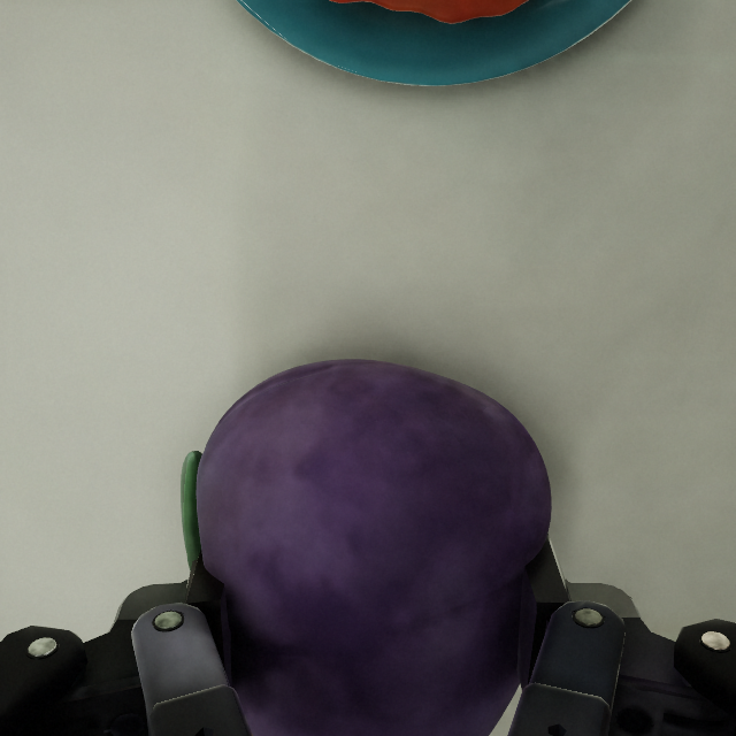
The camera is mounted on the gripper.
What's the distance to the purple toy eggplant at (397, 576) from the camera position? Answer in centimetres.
14.3cm
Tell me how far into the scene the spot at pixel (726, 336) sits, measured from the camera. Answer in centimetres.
19.4cm
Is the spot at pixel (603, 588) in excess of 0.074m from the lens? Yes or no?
yes
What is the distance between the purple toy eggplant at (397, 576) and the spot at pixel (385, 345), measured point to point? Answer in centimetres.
6.4cm
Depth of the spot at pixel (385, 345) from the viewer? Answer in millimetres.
194mm
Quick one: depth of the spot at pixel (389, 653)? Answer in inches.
5.8in
